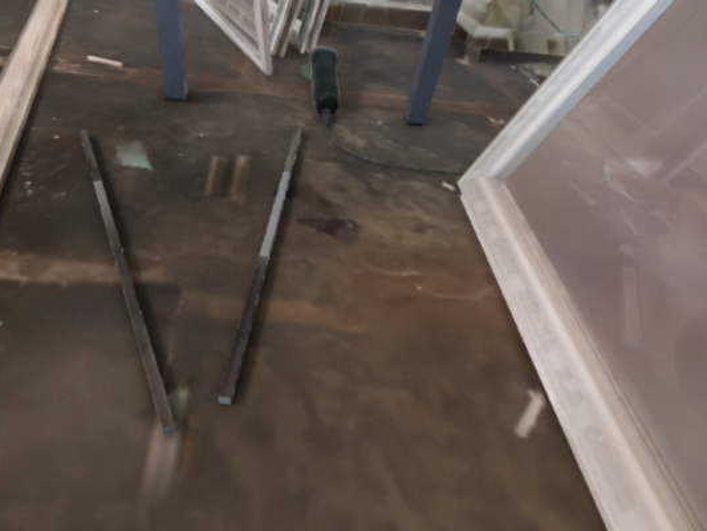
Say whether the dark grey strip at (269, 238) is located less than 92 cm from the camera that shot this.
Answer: Yes.
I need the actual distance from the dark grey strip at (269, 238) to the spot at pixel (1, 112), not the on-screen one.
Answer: roughly 56.4 cm
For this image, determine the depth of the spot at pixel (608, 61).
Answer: The camera is 66.2 cm from the spot at pixel (608, 61).
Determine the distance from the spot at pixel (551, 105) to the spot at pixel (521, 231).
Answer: Straight line: 20.2 cm.
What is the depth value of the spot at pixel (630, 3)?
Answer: Estimated at 63.5 cm.
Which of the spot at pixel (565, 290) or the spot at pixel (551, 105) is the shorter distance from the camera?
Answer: The closer one is the spot at pixel (565, 290).
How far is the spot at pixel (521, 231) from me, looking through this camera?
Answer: The spot at pixel (521, 231) sits about 68.0 cm away.
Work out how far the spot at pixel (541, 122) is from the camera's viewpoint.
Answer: Looks like 72.0 cm.
